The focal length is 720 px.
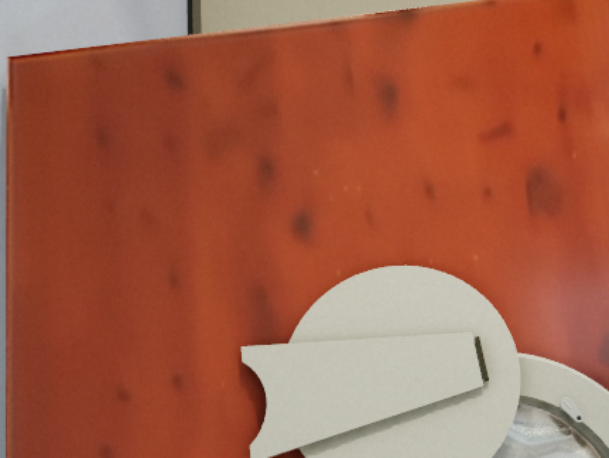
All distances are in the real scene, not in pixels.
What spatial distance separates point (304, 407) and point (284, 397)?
0.67 inches

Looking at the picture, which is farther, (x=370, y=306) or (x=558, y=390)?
(x=370, y=306)

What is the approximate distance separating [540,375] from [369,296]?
13.7cm

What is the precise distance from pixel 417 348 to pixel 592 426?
0.134 m

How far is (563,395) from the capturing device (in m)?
0.496

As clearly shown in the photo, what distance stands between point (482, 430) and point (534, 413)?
0.053 metres

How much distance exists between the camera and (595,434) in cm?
48.8

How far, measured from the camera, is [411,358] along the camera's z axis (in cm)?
50.7

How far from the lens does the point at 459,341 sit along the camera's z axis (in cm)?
50.4

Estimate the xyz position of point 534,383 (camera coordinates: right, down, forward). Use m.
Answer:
(0.165, 0.111, 0.500)

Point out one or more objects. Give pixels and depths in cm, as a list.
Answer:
- beige round backing board (386, 417): 49.3 cm

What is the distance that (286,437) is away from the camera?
504mm

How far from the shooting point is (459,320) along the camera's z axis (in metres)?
0.515

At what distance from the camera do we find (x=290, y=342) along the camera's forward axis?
54.3 cm

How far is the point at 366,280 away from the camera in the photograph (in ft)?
1.801

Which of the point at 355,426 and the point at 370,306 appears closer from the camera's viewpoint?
the point at 355,426

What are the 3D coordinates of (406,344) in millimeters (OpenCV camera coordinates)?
(74, 84, 513)
